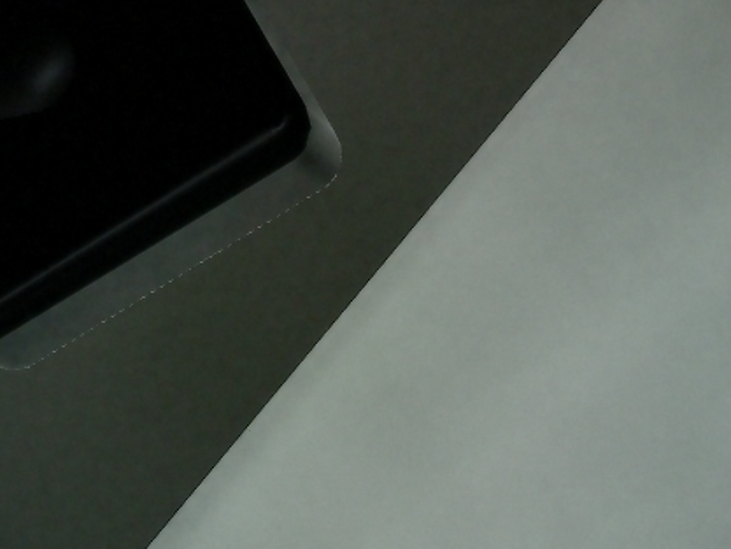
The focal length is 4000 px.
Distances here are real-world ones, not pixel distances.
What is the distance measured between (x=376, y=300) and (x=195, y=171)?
224mm

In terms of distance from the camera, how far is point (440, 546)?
23.34 inches

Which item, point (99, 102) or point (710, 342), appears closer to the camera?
point (99, 102)

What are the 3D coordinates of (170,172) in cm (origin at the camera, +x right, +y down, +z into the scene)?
(-1.9, -1.0, 38.1)

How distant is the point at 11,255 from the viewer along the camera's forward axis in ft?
1.255

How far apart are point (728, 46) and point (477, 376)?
6.6 cm

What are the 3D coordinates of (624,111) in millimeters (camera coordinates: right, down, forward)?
(40, -25, 613)

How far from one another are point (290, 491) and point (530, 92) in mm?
73

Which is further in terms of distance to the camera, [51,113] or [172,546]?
[172,546]

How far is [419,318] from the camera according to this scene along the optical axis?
0.602 meters

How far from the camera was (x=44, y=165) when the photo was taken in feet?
1.257

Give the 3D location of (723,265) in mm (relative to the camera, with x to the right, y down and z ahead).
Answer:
(54, -1, 607)

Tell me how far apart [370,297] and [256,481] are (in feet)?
0.109

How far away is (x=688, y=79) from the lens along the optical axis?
2.017ft

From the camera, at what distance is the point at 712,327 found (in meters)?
0.604

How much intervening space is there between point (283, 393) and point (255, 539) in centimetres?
2.3

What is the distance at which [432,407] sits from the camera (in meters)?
0.599

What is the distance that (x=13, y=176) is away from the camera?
0.384 meters

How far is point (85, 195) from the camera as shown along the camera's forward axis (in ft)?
1.253

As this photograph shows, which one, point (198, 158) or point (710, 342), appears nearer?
point (198, 158)
